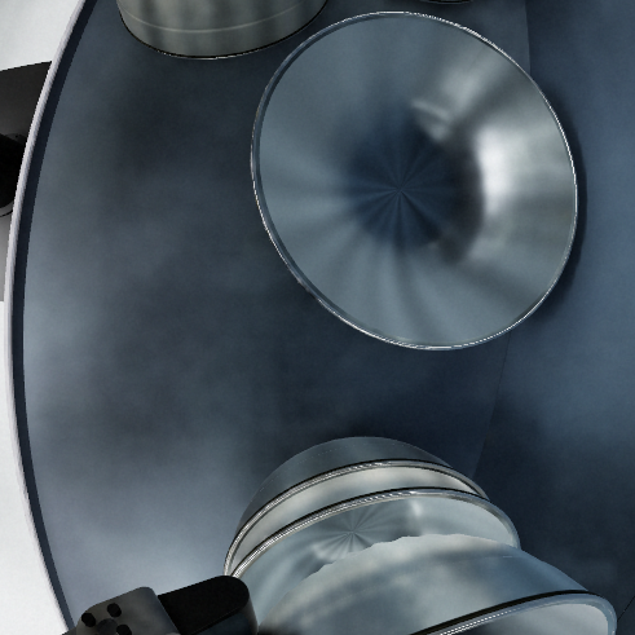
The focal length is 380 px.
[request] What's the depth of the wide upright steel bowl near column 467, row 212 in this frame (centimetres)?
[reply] 20.0cm.
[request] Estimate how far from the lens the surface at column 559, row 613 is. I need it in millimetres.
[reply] 92mm.
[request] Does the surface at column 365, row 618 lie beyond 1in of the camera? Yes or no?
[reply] Yes.
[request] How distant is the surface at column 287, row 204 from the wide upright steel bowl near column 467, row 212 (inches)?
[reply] 4.2in.
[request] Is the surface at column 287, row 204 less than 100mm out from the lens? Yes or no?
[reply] No.
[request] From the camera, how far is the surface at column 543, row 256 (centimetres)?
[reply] 16.6cm.
